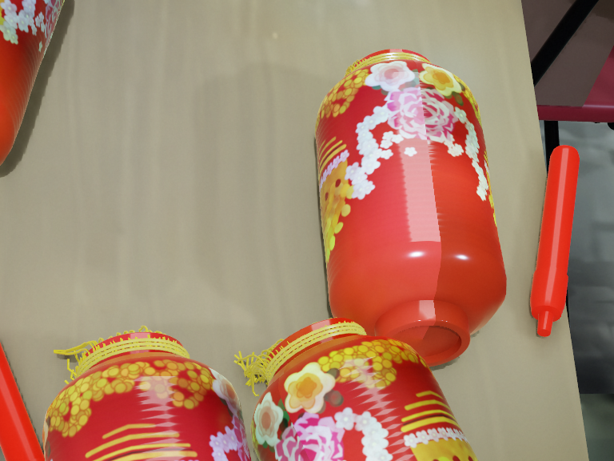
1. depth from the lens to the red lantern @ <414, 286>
That's 83.3 cm.
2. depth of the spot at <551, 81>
That's 147.2 cm.
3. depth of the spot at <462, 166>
That's 87.2 cm.
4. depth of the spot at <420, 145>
That's 87.1 cm.
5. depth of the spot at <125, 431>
That's 72.7 cm.
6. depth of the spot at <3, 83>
That's 86.2 cm.
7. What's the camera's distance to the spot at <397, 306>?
Roughly 84.1 cm.
